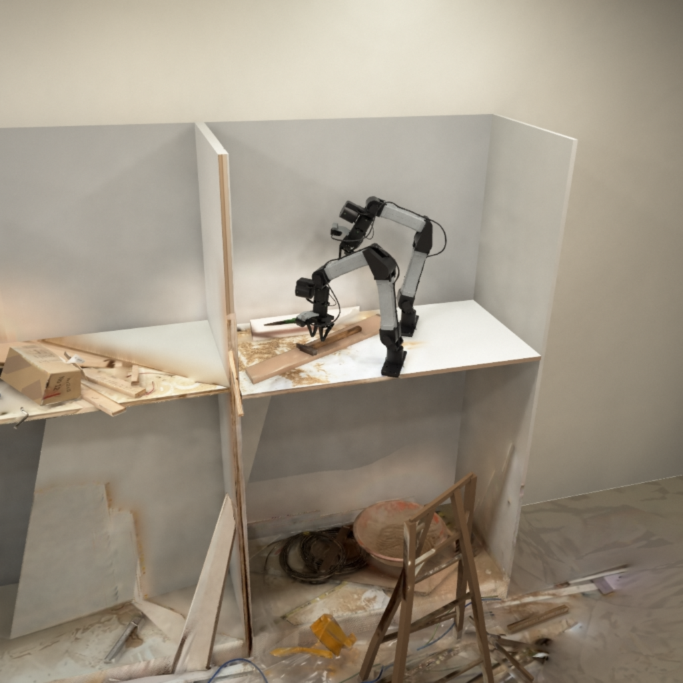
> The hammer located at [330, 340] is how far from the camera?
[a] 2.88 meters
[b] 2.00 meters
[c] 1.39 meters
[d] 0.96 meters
[a] 2.88 meters
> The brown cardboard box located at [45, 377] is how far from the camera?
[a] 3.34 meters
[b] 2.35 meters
[b] 2.35 meters
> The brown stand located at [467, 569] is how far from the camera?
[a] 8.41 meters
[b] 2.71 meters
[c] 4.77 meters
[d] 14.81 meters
[b] 2.71 meters
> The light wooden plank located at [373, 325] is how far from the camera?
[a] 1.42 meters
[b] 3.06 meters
[b] 3.06 meters
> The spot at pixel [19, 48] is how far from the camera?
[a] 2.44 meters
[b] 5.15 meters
[a] 2.44 meters
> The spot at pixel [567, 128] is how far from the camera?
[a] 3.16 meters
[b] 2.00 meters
[a] 3.16 meters
